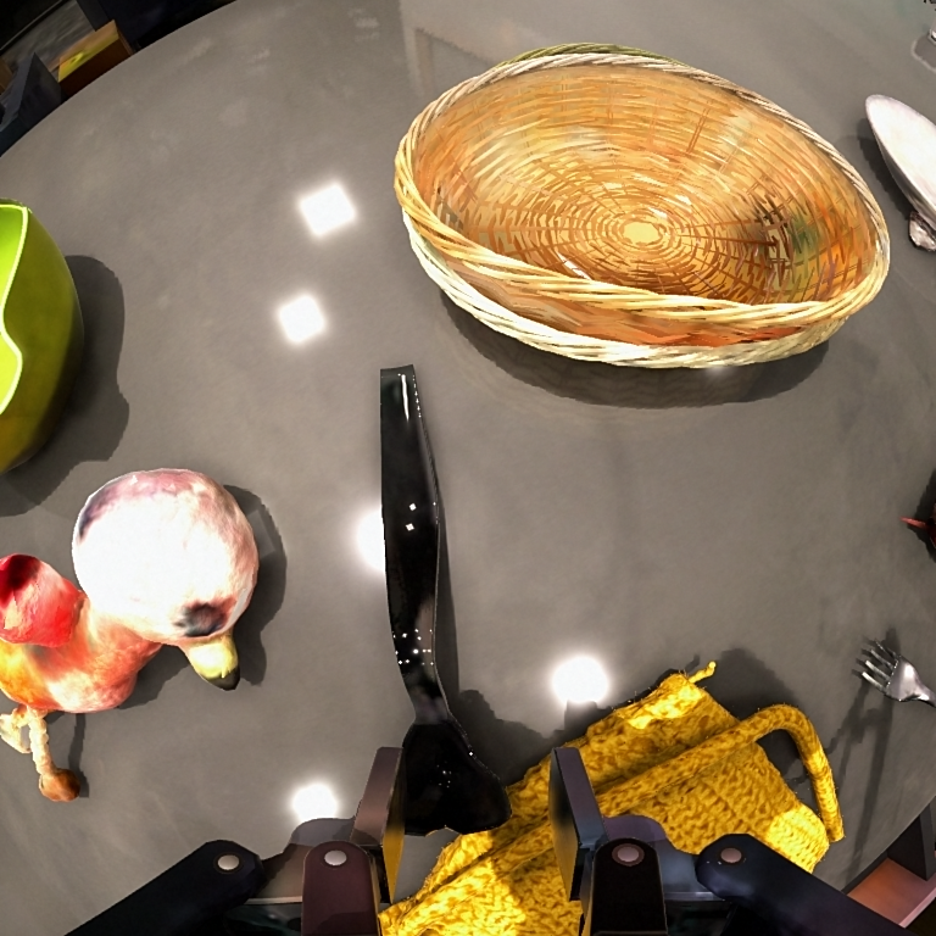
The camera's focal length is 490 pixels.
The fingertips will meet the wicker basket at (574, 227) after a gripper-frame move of 5.2 centimetres right, 19.9 centimetres up and 11.8 centimetres forward.
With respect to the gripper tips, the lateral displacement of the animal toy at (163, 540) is 10.8 centimetres left.
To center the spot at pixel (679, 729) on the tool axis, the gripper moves 8.4 centimetres right and 2.9 centimetres down.
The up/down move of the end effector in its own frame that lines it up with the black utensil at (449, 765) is 5.2 centimetres down.
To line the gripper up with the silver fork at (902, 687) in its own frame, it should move 24.9 centimetres right and 4.9 centimetres down.
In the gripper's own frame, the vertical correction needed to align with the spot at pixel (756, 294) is 16.9 centimetres up.
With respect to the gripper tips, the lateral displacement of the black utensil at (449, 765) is 1.1 centimetres left.
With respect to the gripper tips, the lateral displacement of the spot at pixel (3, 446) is 24.8 centimetres left.
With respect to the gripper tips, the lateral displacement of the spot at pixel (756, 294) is 15.1 centimetres right.
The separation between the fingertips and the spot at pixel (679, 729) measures 10.5 centimetres.
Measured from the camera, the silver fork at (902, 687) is 18.1 centimetres away.
